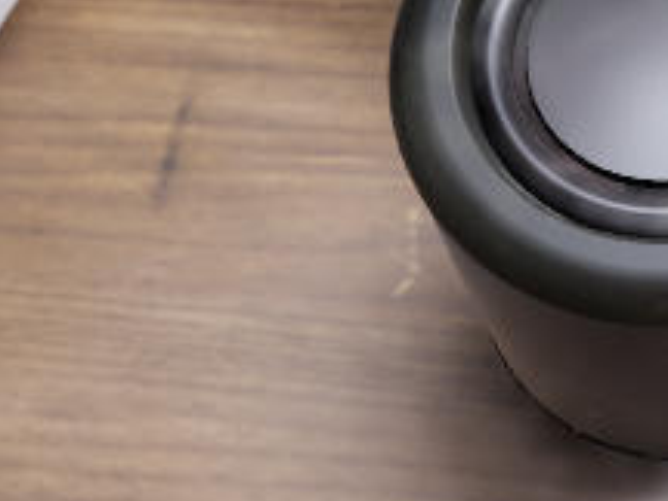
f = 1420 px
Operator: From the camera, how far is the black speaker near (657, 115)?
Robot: It's about 194 mm away.
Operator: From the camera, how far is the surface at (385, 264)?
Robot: It's about 305 mm away.
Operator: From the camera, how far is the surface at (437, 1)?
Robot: It's about 205 mm away.
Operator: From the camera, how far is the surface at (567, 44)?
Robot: It's about 202 mm away.
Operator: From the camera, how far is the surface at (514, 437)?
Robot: It's about 285 mm away.
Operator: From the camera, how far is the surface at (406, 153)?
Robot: It's about 201 mm away.
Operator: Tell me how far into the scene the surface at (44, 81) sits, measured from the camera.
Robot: 341 mm from the camera.
